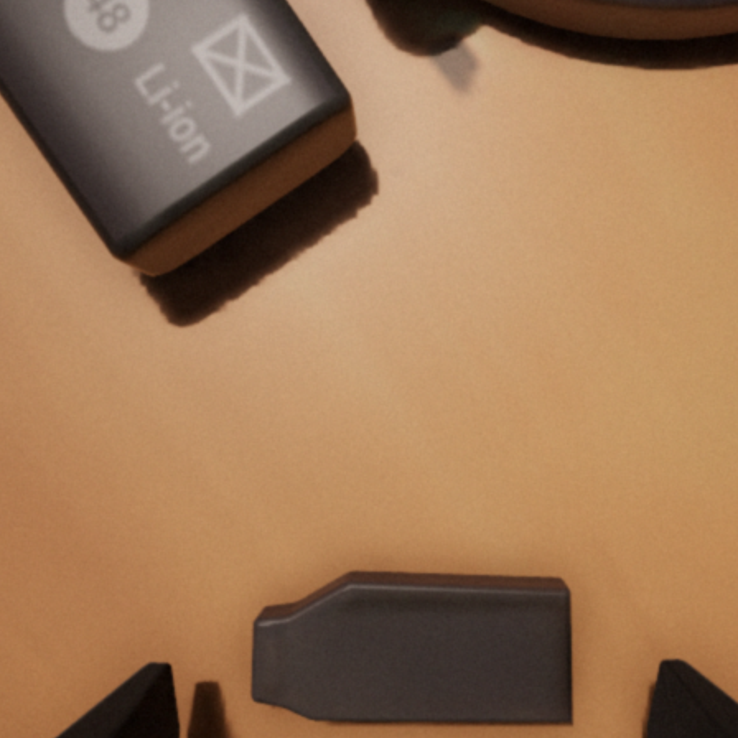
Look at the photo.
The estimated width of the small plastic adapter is 21 millimeters.
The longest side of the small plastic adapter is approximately 46 millimeters.
